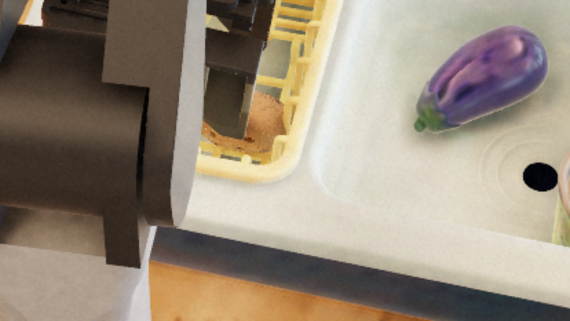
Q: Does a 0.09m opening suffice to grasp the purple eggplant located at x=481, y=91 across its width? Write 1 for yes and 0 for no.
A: 1
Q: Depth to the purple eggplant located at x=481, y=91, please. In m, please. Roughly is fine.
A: About 1.2m.
